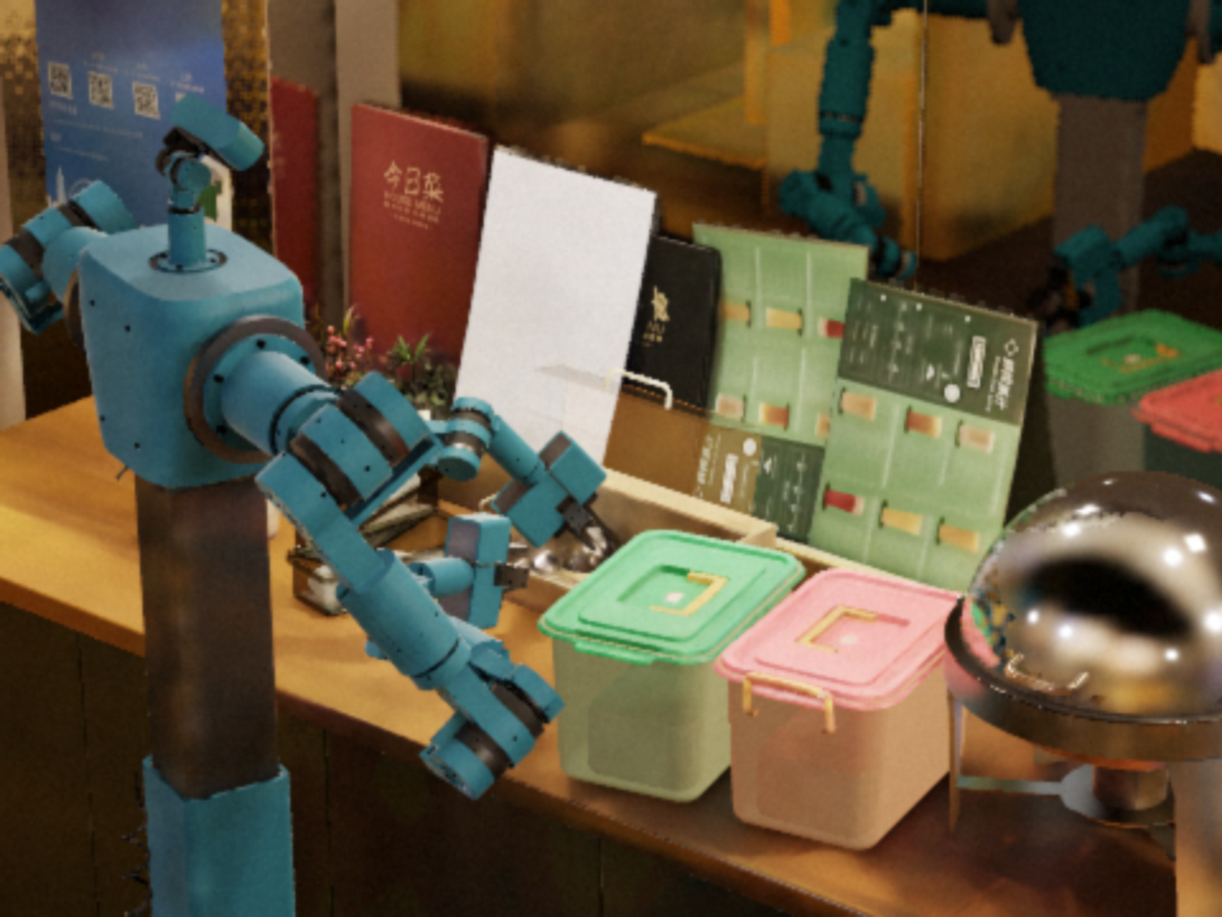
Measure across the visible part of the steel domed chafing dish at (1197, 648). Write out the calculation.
Physical size: about 44.0 cm
Opposite edges: (1085, 817), (1205, 484)
Size in the image = sqrt((1205 - 1085)^2 + (817 - 484)^2) = 354 px
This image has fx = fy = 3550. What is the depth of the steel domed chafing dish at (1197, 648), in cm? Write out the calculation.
Depth = focal length * physical size / size in the image = 3550 * 44.0 / 354 = 441.2 cm
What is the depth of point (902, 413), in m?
4.816
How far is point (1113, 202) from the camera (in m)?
4.555
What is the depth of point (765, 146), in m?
4.877
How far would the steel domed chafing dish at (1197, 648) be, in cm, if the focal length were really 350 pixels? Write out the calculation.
Depth = focal length * physical size / size in the image = 350 * 44.0 / 354 = 43.5 cm
